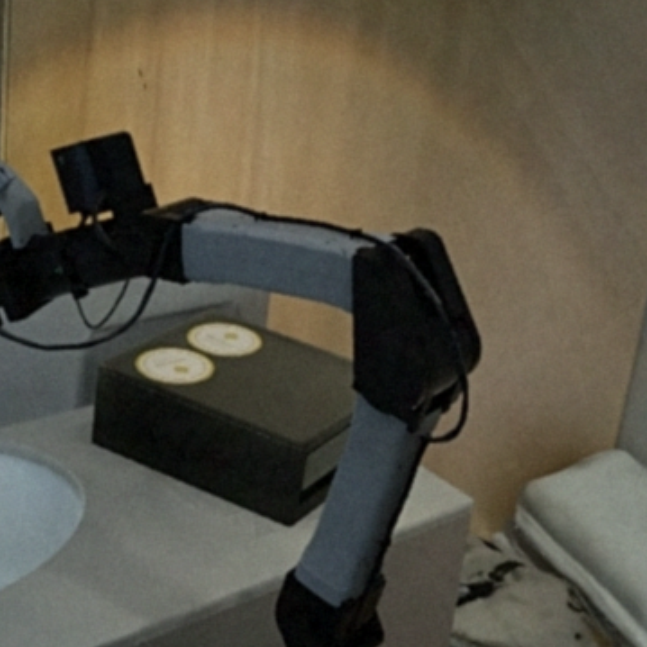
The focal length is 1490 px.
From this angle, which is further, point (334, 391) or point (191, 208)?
point (334, 391)

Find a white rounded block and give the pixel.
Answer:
(640, 574)

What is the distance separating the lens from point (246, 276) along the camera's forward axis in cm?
120.6

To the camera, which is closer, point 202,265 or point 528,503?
point 202,265

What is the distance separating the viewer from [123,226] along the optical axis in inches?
49.97

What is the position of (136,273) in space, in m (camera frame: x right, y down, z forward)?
(-0.162, -0.044, 1.298)

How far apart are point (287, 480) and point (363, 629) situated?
184 mm

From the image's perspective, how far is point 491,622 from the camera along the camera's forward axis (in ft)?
6.374

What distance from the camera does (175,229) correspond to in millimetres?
1223

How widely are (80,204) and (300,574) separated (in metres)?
0.366

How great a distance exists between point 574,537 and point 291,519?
2.523ft

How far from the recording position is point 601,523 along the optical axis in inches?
84.03

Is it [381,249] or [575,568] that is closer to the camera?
[381,249]

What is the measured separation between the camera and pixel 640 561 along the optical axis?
2.080 m

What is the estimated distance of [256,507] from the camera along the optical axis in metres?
1.465

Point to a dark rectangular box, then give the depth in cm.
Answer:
[262,460], 144.5 cm

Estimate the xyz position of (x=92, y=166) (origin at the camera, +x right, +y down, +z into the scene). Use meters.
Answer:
(-0.196, -0.134, 1.278)

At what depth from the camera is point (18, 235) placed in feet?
4.320

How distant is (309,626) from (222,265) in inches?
12.15
